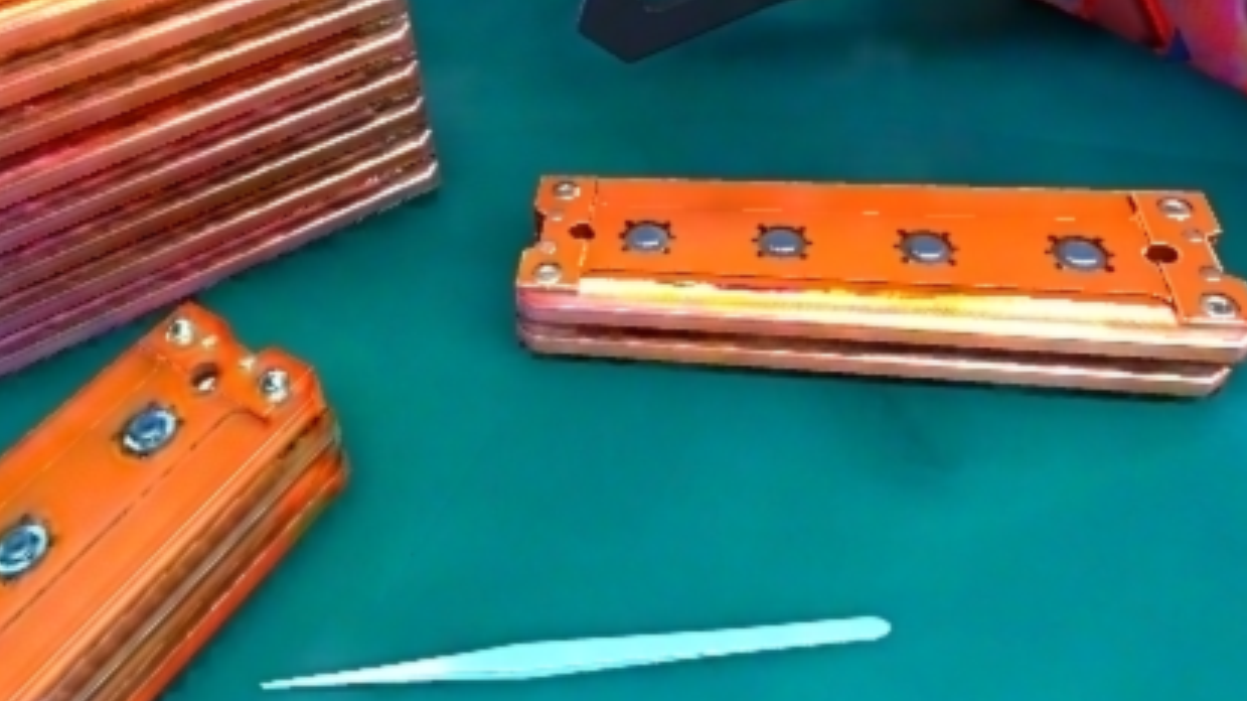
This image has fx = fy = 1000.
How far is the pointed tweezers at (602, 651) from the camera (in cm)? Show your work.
Real span ≈ 14.1 cm
Opposite edges: (303, 685), (884, 621)
Span in pixels = √((884 − 303)² + (685 − 621)²) = 585 px
Distance = focal length × real span / span in pixels = 1000 × 14.1 / 585 = 24.1 cm
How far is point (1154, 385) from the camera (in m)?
0.27
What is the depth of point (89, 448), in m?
0.26
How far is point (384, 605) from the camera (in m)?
0.26
